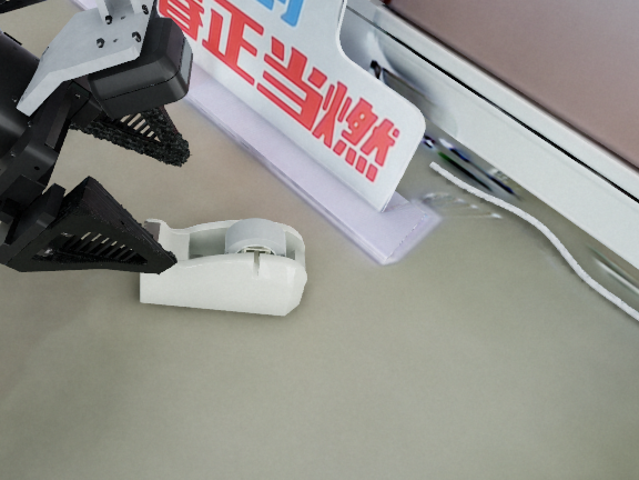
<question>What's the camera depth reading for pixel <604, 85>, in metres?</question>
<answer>~0.358 m</answer>
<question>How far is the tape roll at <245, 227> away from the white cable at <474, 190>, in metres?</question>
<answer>~0.268 m</answer>
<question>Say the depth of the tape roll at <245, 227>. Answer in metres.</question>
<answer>~0.348 m</answer>
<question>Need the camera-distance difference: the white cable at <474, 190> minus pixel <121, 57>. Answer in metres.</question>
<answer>~0.307 m</answer>
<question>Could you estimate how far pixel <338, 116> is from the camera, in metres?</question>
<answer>~0.444 m</answer>
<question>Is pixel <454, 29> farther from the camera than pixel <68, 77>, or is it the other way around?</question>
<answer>pixel <454, 29></answer>
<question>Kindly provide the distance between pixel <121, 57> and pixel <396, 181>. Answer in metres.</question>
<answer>~0.273 m</answer>
